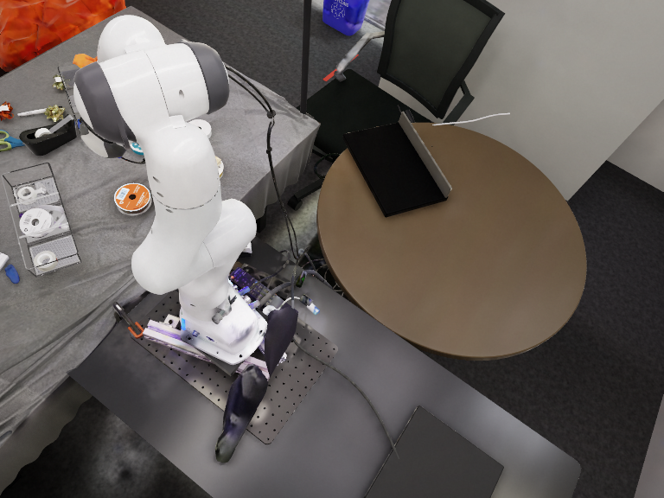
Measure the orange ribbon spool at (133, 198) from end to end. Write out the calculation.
Actual size ≈ 9.7 cm
Endpoints: (116, 204), (149, 193)
Apparent size = √((149 − 116)² + (204 − 193)²) = 35 px
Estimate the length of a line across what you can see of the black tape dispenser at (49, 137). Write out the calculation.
Actual size ≈ 7.2 cm
Endpoints: (45, 126), (54, 149)
Apparent size = √((54 − 45)² + (149 − 126)²) = 25 px
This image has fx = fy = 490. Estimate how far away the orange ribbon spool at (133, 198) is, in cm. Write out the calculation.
Depth = focal length × actual size / apparent size = 490 × 9.7 / 35 = 135.8 cm
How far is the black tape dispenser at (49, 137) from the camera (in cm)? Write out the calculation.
Depth = focal length × actual size / apparent size = 490 × 7.2 / 25 = 141.1 cm
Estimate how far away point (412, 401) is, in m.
1.28
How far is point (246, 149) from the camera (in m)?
1.63
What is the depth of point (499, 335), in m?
1.44
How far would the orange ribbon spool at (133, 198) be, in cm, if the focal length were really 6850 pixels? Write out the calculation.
Depth = focal length × actual size / apparent size = 6850 × 9.7 / 35 = 1898.4 cm
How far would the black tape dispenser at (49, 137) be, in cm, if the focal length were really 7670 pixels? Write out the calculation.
Depth = focal length × actual size / apparent size = 7670 × 7.2 / 25 = 2209.0 cm
